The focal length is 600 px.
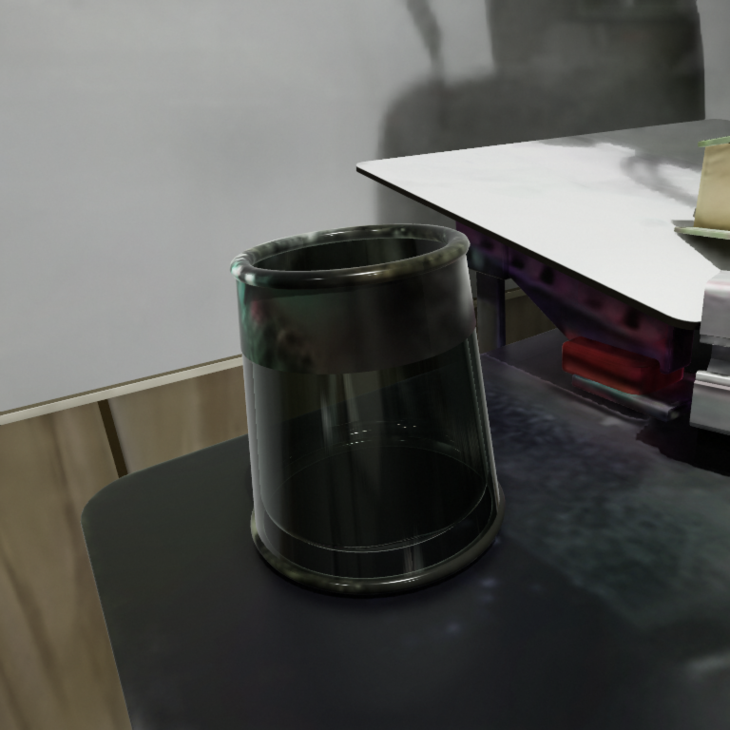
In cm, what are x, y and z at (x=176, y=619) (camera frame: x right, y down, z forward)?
(-4.1, 5.5, 13.1)

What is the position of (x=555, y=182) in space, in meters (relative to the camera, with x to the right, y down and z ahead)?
(0.090, -0.086, 0.283)

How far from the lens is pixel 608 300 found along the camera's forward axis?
0.670 ft

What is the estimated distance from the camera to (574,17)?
547 millimetres

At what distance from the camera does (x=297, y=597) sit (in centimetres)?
13.4

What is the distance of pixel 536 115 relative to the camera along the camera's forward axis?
0.560 m

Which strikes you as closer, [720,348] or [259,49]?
[720,348]

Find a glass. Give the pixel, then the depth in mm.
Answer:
(347, 464), 123 mm

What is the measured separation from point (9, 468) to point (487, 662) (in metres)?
0.442

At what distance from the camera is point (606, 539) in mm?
141

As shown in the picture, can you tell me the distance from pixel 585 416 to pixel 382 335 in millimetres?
109

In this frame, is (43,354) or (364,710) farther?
(43,354)

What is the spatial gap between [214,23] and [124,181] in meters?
0.126

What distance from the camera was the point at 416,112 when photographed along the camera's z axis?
50.6 centimetres

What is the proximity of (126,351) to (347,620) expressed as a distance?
382mm

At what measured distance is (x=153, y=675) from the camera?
0.118 m

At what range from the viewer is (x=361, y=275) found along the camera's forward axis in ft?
0.364

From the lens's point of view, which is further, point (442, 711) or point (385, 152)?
point (385, 152)
